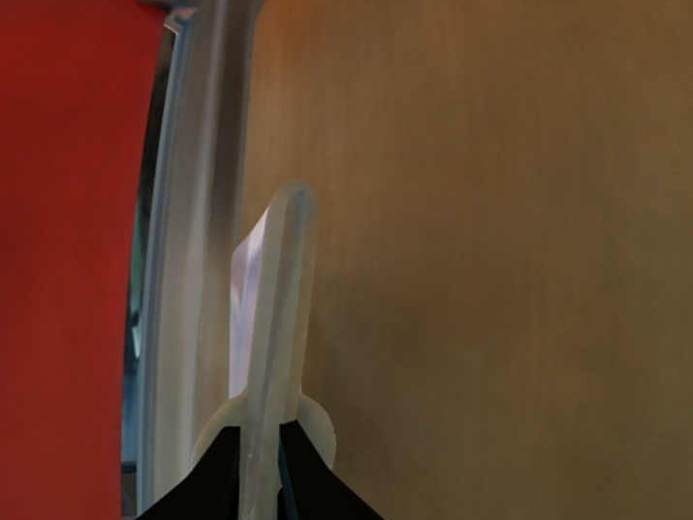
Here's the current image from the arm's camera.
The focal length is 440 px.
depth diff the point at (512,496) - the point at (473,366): -27 mm.
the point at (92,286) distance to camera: 314 mm.
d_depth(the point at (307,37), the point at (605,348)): 171 mm.
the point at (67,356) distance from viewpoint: 293 mm.
